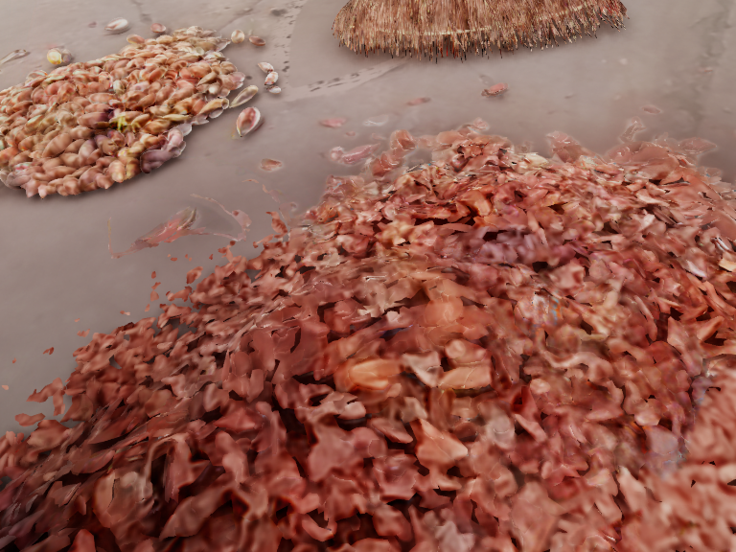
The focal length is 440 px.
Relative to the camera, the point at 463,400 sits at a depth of 0.245 meters.
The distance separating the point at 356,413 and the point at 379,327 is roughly 0.048 meters.
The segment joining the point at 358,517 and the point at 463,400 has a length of 0.082 meters.
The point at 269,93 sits 0.478 meters from the camera.
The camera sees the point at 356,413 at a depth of 0.226 meters.
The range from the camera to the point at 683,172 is 0.325 meters.
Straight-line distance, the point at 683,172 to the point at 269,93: 0.390 meters.
